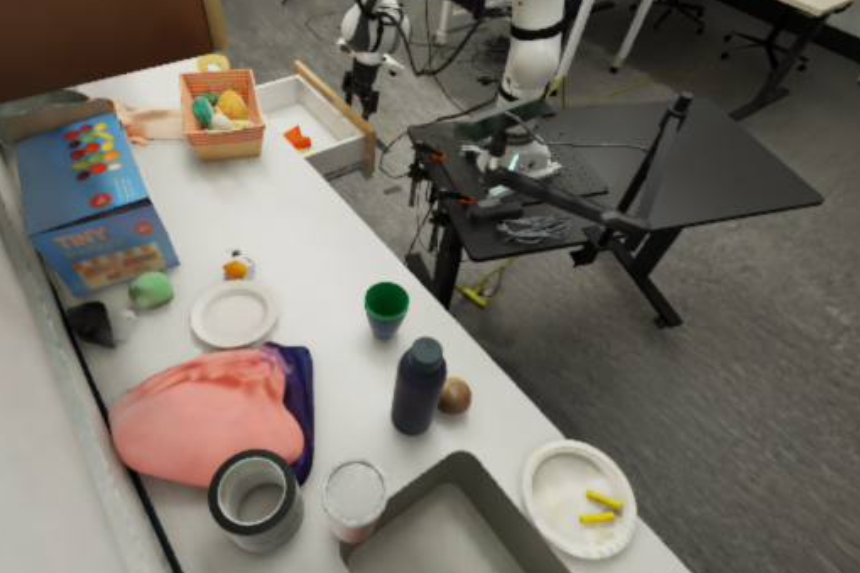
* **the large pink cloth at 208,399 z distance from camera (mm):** 770
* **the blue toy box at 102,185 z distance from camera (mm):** 855
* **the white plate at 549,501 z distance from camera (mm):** 762
